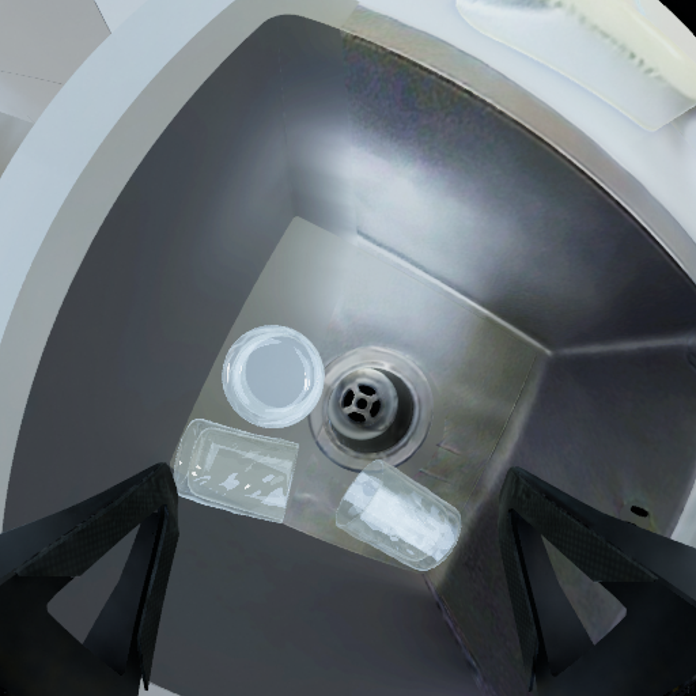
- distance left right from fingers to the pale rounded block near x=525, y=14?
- Right by 8.6 centimeters.
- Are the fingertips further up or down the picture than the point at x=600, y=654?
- Up.
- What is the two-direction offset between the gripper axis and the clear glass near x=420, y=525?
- Right by 5.9 centimeters, then down by 16.1 centimeters.
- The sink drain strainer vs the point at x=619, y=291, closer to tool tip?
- The point at x=619, y=291.
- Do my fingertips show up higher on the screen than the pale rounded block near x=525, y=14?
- No.
